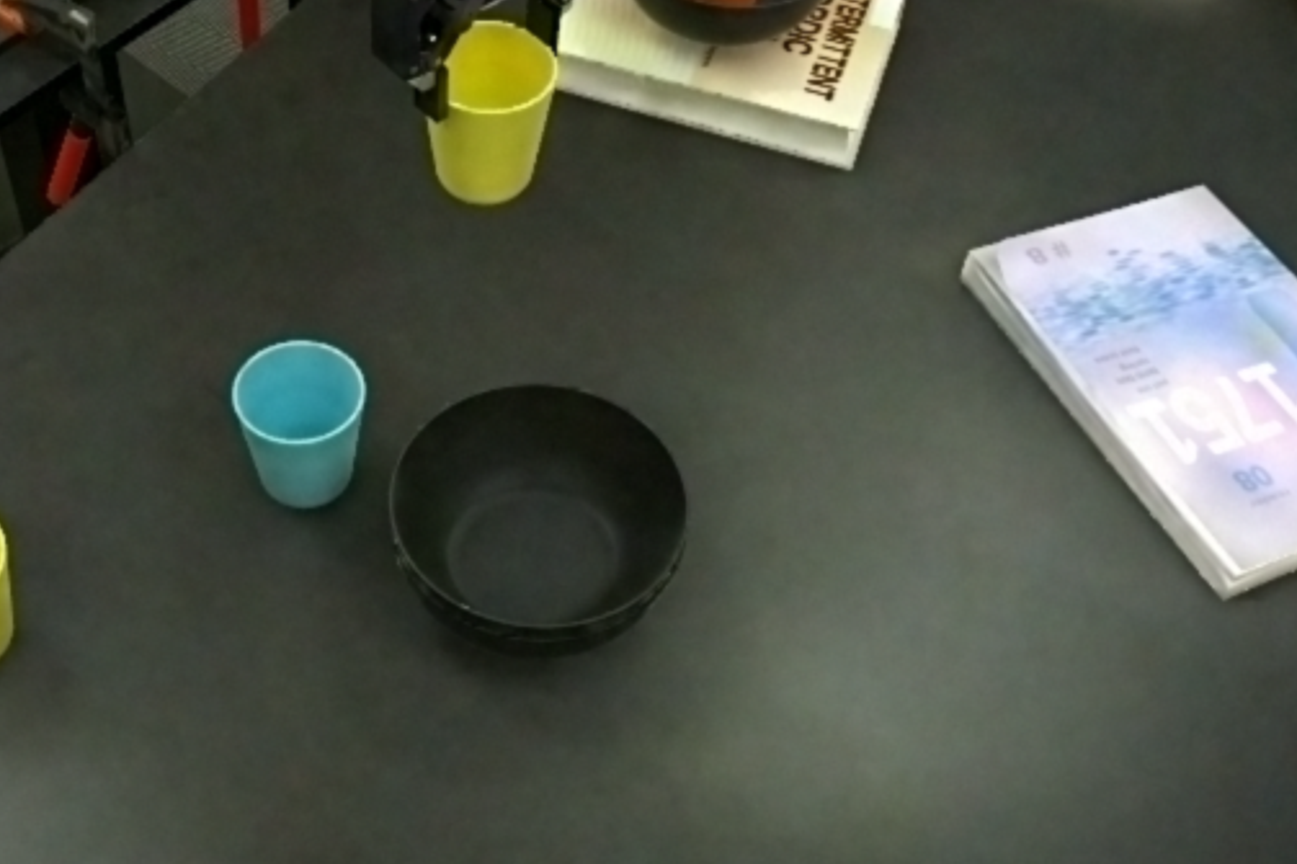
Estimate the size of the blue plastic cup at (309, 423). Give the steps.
True span ~ 10.1 cm
Edges: (280, 343), (336, 497)
Apparent span = sqrt((336 - 280)**2 + (497 - 343)**2) = 164 px
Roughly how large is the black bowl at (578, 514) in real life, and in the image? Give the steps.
True span ~ 17.3 cm
Edges: (389, 509), (691, 509)
Apparent span = 691 - 389 = 302 px
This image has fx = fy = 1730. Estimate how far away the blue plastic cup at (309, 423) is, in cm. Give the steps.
Distance from the camera = focal length * true span / apparent span = 1730 * 10.1 / 164 = 106.5 cm
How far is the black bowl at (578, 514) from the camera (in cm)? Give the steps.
Distance from the camera = focal length * true span / apparent span = 1730 * 17.3 / 302 = 99.1 cm
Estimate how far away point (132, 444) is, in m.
1.087
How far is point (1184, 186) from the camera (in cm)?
127.4
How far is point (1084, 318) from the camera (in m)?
1.160
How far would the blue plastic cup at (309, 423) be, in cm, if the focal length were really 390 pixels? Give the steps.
Distance from the camera = focal length * true span / apparent span = 390 * 10.1 / 164 = 24.0 cm
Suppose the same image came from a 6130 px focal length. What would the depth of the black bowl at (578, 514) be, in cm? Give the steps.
Distance from the camera = focal length * true span / apparent span = 6130 * 17.3 / 302 = 351.2 cm
